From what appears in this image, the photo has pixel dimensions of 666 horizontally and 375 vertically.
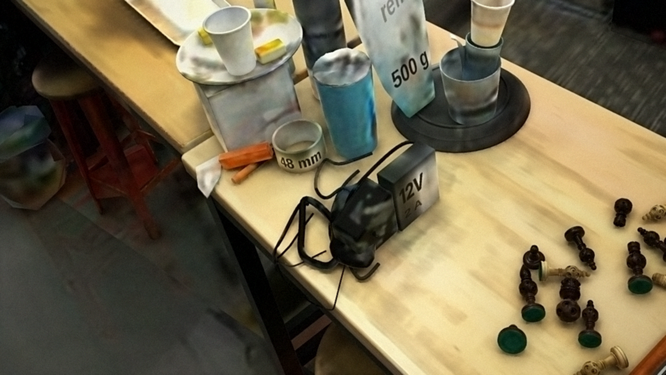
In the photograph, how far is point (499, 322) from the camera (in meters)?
0.981

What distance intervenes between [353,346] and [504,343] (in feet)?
1.544

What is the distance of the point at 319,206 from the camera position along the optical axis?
115.9 centimetres

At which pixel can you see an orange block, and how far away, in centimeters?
[243, 157], 126.5 centimeters

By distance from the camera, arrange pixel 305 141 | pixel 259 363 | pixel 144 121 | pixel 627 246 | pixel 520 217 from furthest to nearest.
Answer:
1. pixel 259 363
2. pixel 144 121
3. pixel 305 141
4. pixel 520 217
5. pixel 627 246

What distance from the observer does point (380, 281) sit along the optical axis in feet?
3.491

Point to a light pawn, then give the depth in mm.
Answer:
[549,272], 999 mm

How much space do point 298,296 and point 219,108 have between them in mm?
1156

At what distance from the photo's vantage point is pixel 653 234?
1013 millimetres

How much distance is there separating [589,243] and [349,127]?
42.2cm

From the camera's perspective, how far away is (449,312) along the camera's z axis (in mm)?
1006

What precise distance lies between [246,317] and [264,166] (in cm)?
106.7

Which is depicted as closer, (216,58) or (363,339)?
(363,339)

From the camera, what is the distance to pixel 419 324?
1.001 meters

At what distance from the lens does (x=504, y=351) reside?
3.092ft

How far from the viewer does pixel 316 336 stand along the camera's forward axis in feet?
6.249

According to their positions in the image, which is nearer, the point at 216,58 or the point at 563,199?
the point at 563,199

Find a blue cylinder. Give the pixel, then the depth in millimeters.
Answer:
[345, 88], 1133 millimeters

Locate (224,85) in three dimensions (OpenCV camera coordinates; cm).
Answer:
(-18.0, -17.0, 118.3)

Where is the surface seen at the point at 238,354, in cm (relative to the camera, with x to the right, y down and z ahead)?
(-28.7, 50.6, 215.4)
